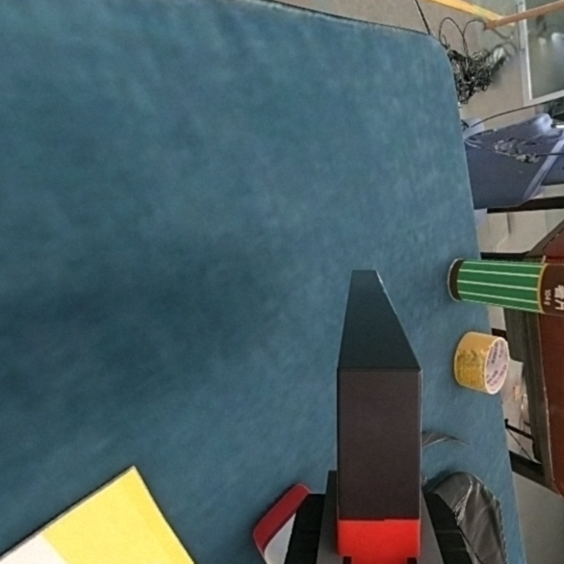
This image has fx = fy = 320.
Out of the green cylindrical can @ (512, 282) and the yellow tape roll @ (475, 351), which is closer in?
green cylindrical can
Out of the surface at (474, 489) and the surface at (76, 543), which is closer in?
surface at (76, 543)
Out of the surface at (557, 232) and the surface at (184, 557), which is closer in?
surface at (184, 557)
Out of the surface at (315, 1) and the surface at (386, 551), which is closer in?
surface at (386, 551)
